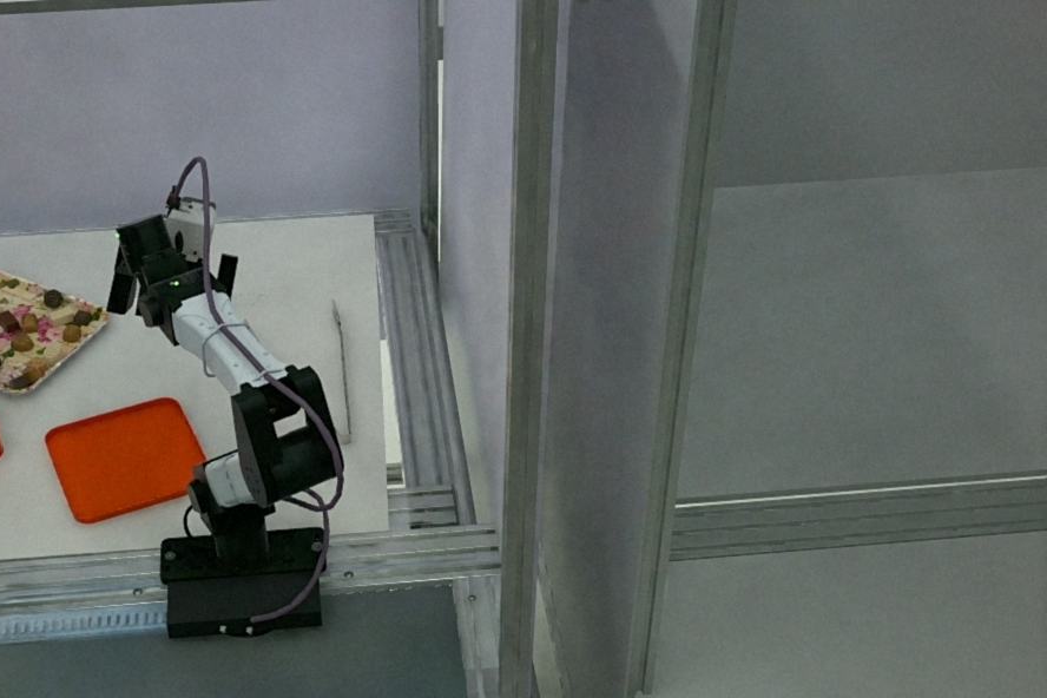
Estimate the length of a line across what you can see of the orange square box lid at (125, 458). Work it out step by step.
True size ≈ 18.8 cm
Edges: (58, 479), (196, 438)
Size in pixels = √((196 - 58)² + (479 - 438)²) = 144 px
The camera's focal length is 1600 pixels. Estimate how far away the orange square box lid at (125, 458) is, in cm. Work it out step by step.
Depth = focal length × true size / size in pixels = 1600 × 18.8 / 144 = 208.9 cm
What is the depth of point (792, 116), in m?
2.594
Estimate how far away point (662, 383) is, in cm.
152.3
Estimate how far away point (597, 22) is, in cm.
168.2
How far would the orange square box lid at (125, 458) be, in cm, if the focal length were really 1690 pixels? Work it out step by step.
Depth = focal length × true size / size in pixels = 1690 × 18.8 / 144 = 220.6 cm
